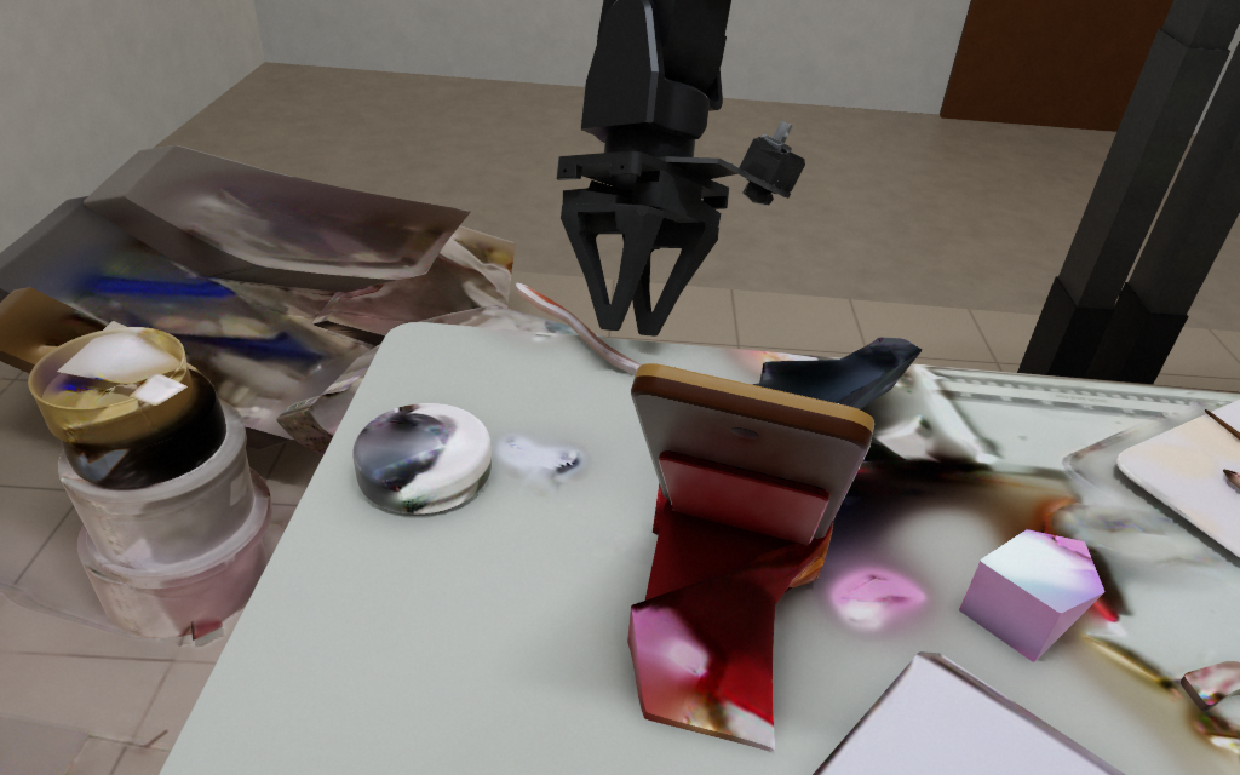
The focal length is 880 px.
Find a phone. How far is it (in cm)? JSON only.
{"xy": [728, 423], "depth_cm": 28.6}
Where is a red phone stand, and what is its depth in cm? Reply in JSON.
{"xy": [681, 653], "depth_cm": 38.1}
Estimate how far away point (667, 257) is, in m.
2.426
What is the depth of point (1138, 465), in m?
0.507
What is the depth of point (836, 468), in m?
0.298
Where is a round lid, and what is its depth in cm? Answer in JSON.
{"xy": [446, 445], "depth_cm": 46.9}
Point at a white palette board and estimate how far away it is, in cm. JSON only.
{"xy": [1184, 459], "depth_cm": 51.3}
